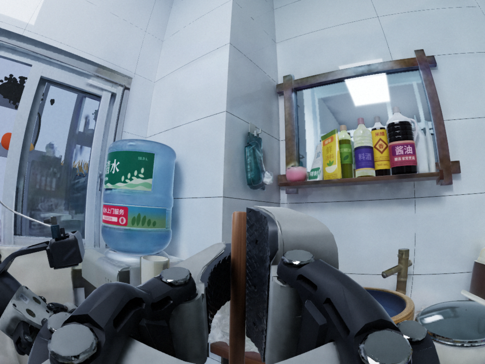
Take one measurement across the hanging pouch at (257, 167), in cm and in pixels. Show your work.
Actual size ≈ 22.5 cm
Endpoints: (252, 133), (261, 190)
Size in the image = sqrt((261 - 252)^2 + (190 - 133)^2) = 58 px
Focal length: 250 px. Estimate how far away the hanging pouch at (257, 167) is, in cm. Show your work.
Distance = focal length * actual size / size in the image = 250 * 22.5 / 58 = 97.0 cm
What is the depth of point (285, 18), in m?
1.257
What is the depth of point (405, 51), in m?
0.855
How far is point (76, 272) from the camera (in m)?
0.797
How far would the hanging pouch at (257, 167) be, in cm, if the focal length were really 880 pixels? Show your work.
Distance = focal length * actual size / size in the image = 880 * 22.5 / 58 = 341.4 cm
